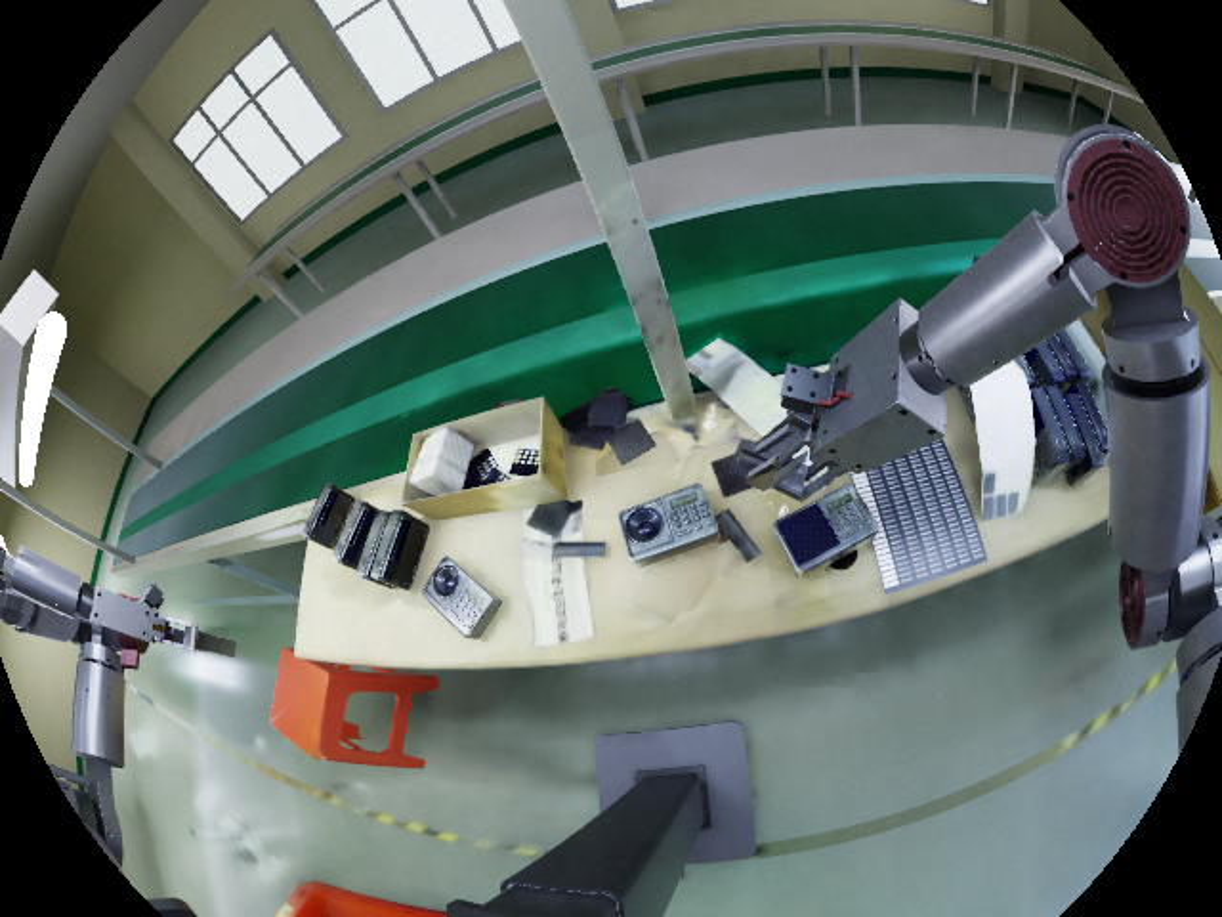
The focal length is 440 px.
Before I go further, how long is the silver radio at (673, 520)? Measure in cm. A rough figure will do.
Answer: 11
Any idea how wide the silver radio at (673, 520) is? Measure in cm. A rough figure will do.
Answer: 7
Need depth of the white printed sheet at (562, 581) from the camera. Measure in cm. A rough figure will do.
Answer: 55
